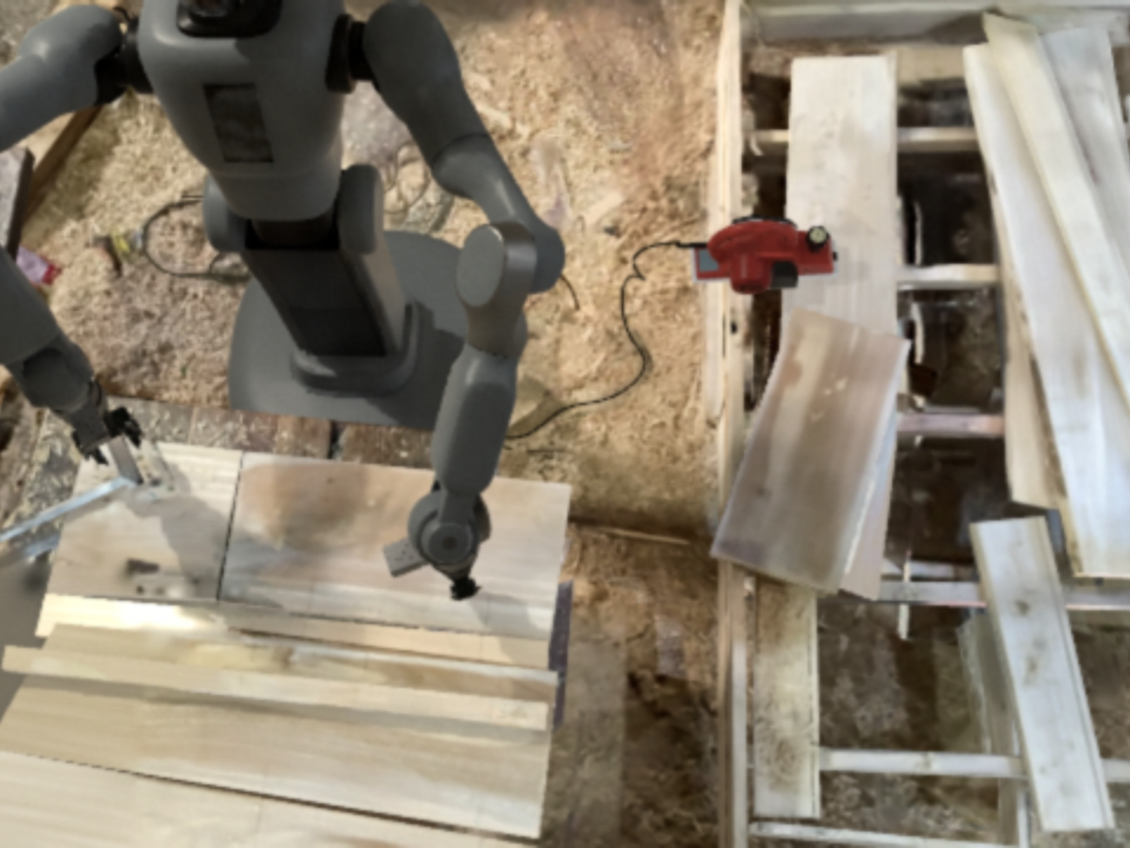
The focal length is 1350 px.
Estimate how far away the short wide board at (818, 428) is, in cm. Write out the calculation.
Physical size ≈ 51.2 cm
Edge pixels: (772, 576), (852, 323)
Size in the image = √((852 − 772)² + (576 − 323)²) = 265 px
Depth = focal length × physical size ÷ size in the image = 1350 × 51.2 ÷ 265 = 260.8 cm
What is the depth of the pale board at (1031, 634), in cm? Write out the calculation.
Physical size ≈ 53.4 cm
Edge pixels: (1005, 520), (1077, 831)
Size in the image = √((1077 − 1005)² + (831 − 520)²) = 319 px
Depth = focal length × physical size ÷ size in the image = 1350 × 53.4 ÷ 319 = 226.0 cm
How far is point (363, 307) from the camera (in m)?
2.395
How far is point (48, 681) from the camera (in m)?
2.036
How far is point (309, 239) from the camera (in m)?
2.104
